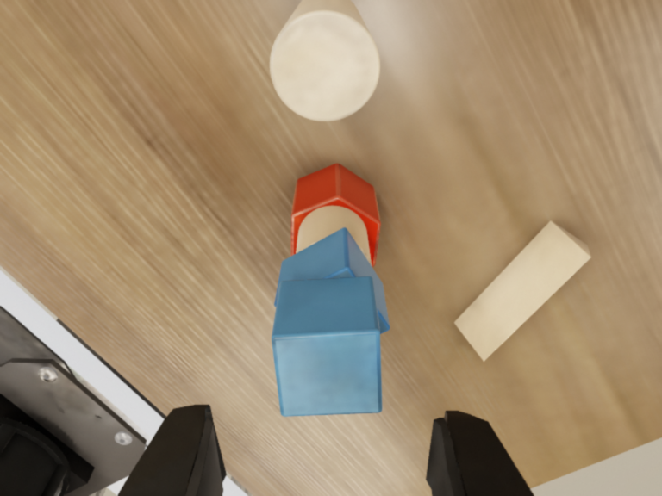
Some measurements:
### Find which of the wooden triangular prism at [554, 246] and the blue cube at [329, 346] lies farther from the camera.
the wooden triangular prism

### In this picture, how far from the camera is the red hexagonal block at [321, 185]?
approx. 23.5cm

### Of the two, the surface at [102, 102] and the tall wooden cylinder at [303, 73], which is closest to the camera?
the tall wooden cylinder at [303, 73]

### need distance the blue cube at [329, 346] to the wooden triangular prism at [554, 246]
approx. 16.5cm

### Work out how much farther the surface at [553, 375] lies from the camera than the surface at [47, 156] does.
approx. 6.8cm

